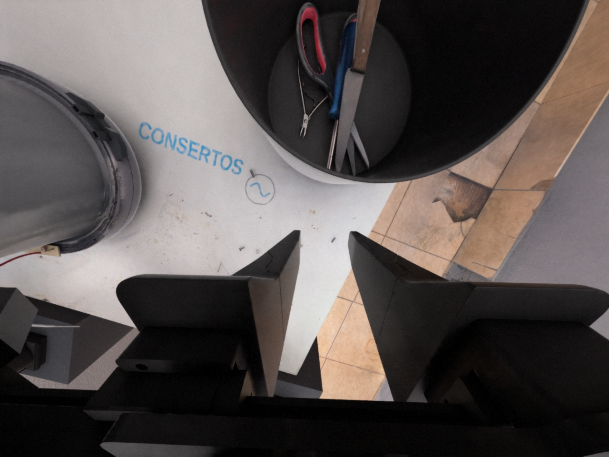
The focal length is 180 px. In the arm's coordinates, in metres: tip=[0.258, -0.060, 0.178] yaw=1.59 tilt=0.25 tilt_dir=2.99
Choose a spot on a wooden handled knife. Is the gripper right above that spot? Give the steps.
Wooden handled knife: at (368, 15)
Spot straight below the gripper: (310, 207)
Error right in the picture ≈ 0.038 m
Error up in the picture ≈ 0.165 m
Picture right, in the arm's axes = (cos(yaw), sin(yaw)) = (cos(1.59), sin(1.59)) = (-0.019, 1.000)
Picture up, in the arm's axes = (-sin(yaw), cos(yaw)) = (-1.000, -0.019)
Move = error right * picture right + error up * picture up = 0.038 * (-0.019, 1.000) + 0.165 * (-1.000, -0.019) = (-0.166, 0.035) m
Goal = tip + move = (0.258, -0.060) + (-0.166, 0.035) = (0.092, -0.025) m
Distance to move = sqrt((-0.166)^2 + 0.035^2) = 0.170 m
Lined up (within 0.02 m)? 0.170 >= 0.02, so no
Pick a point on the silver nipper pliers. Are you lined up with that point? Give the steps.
Silver nipper pliers: at (306, 121)
Spot straight below the gripper: (310, 207)
Error right in the picture ≈ -0.009 m
Error up in the picture ≈ 0.112 m
Picture right, in the arm's axes = (cos(yaw), sin(yaw)) = (cos(1.59), sin(1.59)) = (-0.019, 1.000)
Picture up, in the arm's axes = (-sin(yaw), cos(yaw)) = (-1.000, -0.019)
Move = error right * picture right + error up * picture up = -0.009 * (-0.019, 1.000) + 0.112 * (-1.000, -0.019) = (-0.112, -0.011) m
Goal = tip + move = (0.258, -0.060) + (-0.112, -0.011) = (0.146, -0.071) m
Distance to move = sqrt((-0.112)^2 + (-0.011)^2) = 0.113 m
Lined up (within 0.02 m)? 0.113 >= 0.02, so no
